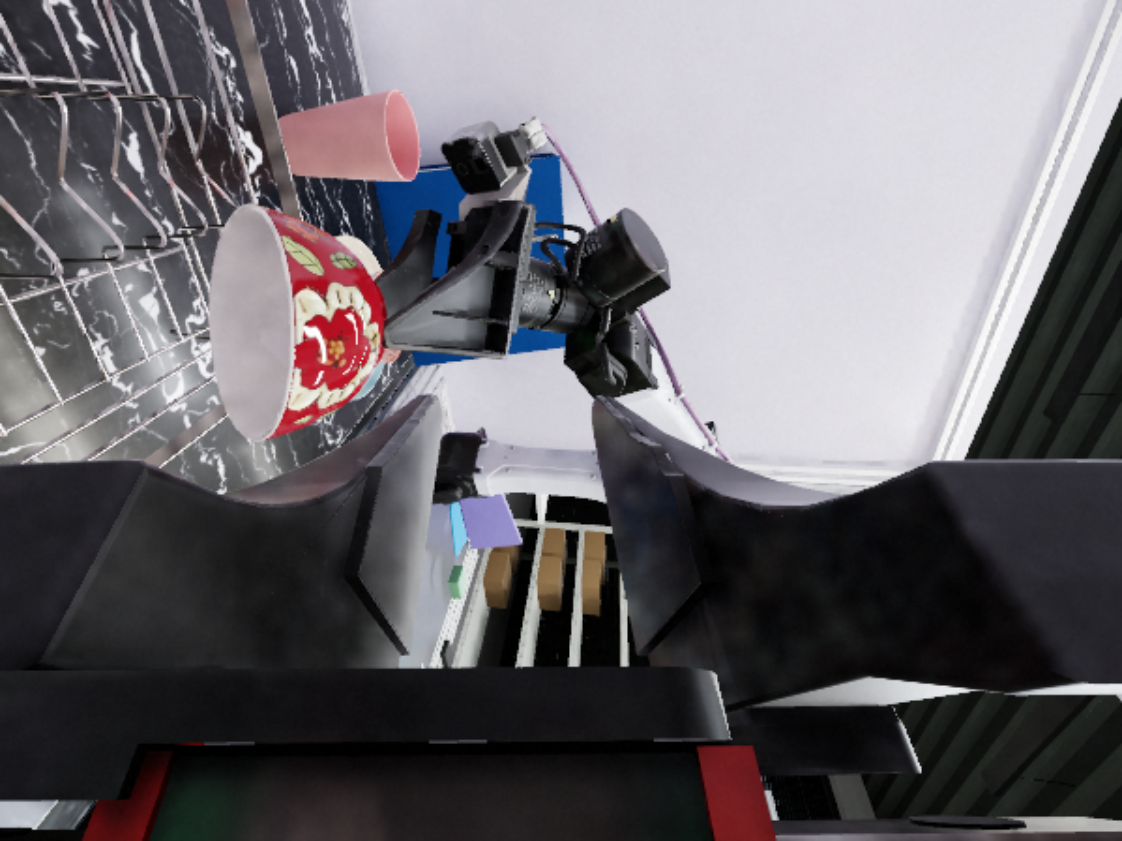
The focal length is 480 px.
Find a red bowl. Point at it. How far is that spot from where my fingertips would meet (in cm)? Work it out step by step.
Where the fingertips would meet: at (516, 392), depth ≈ 14.1 cm
Red bowl: at (272, 339), depth ≈ 29.9 cm
Forward = object depth - fingertip depth = 29.9 - 14.1 = 15.8 cm
Right of the fingertips ≈ -15.1 cm
Down from the fingertips ≈ -1.9 cm
Total distance = √(forward² + right² + down²) = √(15.8² + (-15.1)² + (-1.9)²) = 21.9 cm
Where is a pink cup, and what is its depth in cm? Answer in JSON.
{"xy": [343, 143], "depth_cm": 47.6}
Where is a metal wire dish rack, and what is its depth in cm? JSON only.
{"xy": [62, 283], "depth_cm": 28.0}
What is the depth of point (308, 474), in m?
0.08
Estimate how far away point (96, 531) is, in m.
0.03
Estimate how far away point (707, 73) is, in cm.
69.3
